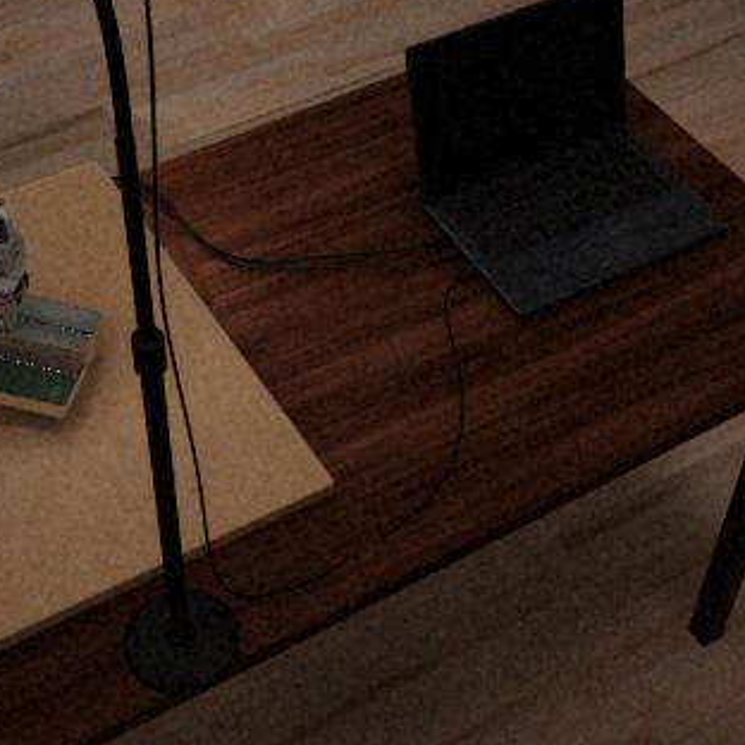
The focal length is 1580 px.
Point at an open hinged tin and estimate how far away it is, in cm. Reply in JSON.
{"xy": [46, 364], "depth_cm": 175.6}
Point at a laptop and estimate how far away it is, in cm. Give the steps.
Location: (507, 144)
Endpoints: (485, 19), (599, 288)
Apparent span = √((599 − 485)² + (288 − 19)²) = 292 px
True span ≈ 35.5 cm
Distance from the camera = focal length × true span / apparent span = 1580 × 35.5 / 292 = 192.1 cm
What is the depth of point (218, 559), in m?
1.642
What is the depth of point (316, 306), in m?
1.889
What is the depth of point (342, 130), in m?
2.108
